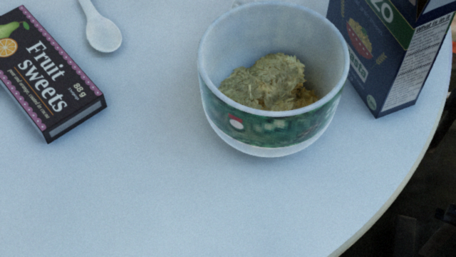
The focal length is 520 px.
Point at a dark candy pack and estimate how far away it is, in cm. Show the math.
Pixel: (48, 108)
Endpoints: (10, 95), (65, 52)
Apparent size = sqrt((65 - 10)**2 + (95 - 52)**2) = 70 px
Physical size ~ 6.6 cm
Distance = focal length * physical size / apparent size = 520 * 6.6 / 70 = 49.0 cm
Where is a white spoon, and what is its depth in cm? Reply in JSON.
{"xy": [112, 39], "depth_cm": 53.4}
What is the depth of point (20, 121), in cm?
48.3
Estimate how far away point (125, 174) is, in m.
0.45
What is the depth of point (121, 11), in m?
0.56
